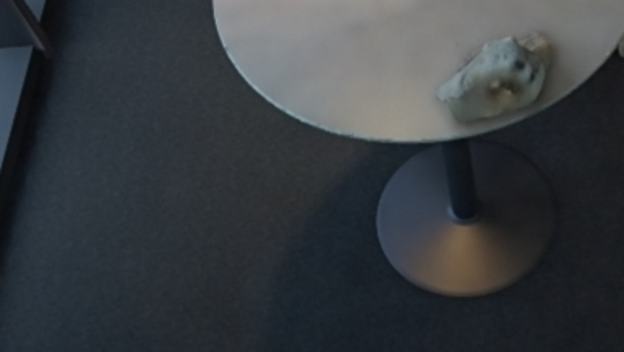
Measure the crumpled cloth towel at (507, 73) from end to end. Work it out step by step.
Physical size ≈ 23.4 cm
Opposite edges: (436, 97), (551, 59)
Size in pixels = √((551 − 436)² + (97 − 59)²) = 121 px
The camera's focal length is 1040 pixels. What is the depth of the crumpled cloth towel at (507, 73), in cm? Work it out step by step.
Distance from the camera = focal length × physical size / size in pixels = 1040 × 23.4 / 121 = 201.1 cm
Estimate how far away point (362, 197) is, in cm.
318.0
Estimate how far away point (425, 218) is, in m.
3.090
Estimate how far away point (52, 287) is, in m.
3.128
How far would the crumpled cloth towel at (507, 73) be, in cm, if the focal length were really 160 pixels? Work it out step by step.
Distance from the camera = focal length × physical size / size in pixels = 160 × 23.4 / 121 = 30.9 cm
